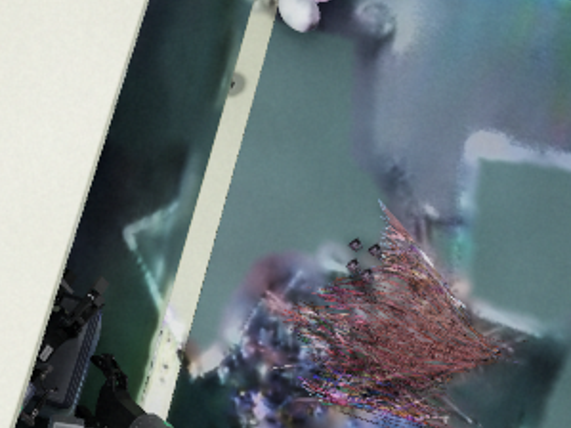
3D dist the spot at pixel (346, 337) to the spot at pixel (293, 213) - 0.7ft
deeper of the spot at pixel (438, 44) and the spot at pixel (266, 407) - The spot at pixel (438, 44)
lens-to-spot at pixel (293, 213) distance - 5.6ft
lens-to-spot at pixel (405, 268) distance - 5.6ft
